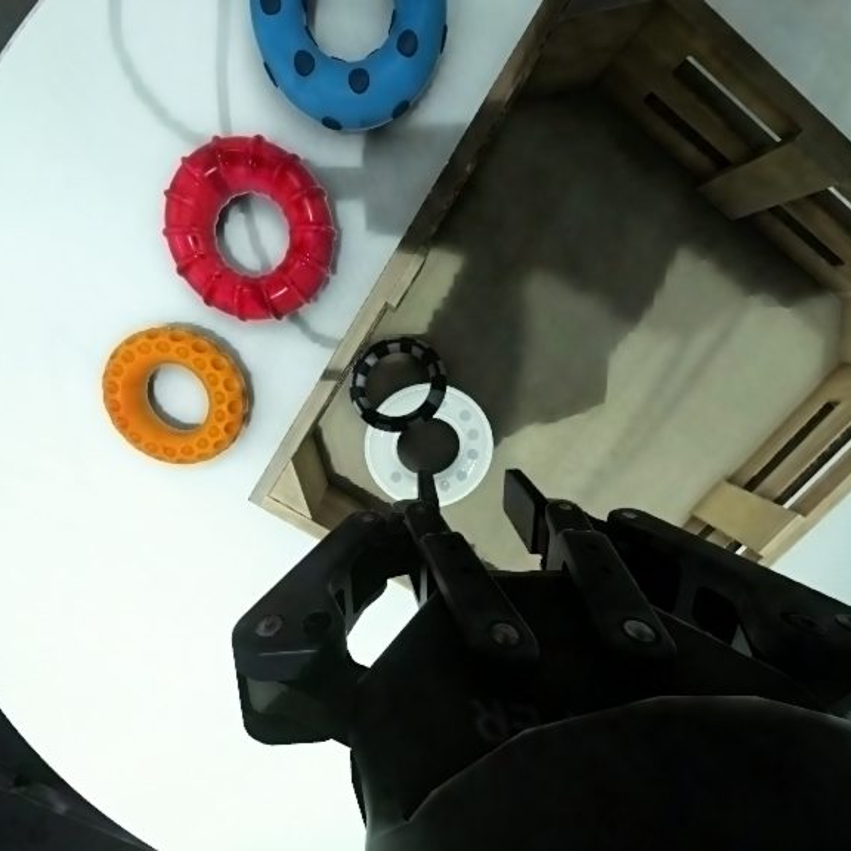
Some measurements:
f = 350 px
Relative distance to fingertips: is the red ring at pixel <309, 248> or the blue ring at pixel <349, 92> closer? the red ring
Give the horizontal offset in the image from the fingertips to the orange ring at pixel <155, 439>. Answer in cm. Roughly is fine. left 19 cm
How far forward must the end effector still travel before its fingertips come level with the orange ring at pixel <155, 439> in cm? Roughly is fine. 5 cm
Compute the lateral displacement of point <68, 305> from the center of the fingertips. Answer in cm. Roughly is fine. left 24 cm
